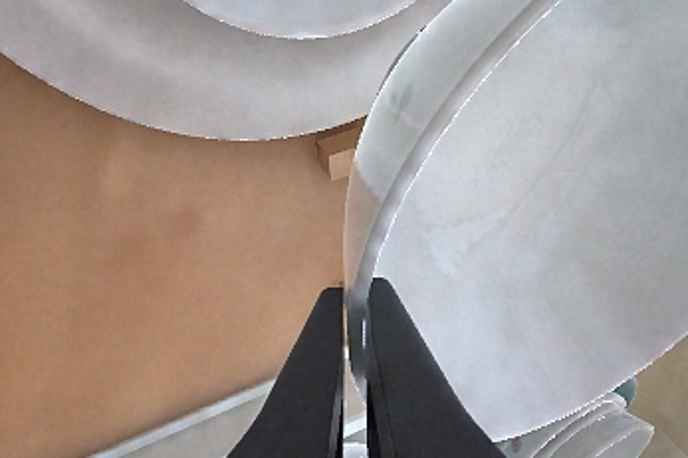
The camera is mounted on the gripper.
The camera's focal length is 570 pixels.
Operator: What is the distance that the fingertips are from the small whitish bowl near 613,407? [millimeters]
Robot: 403
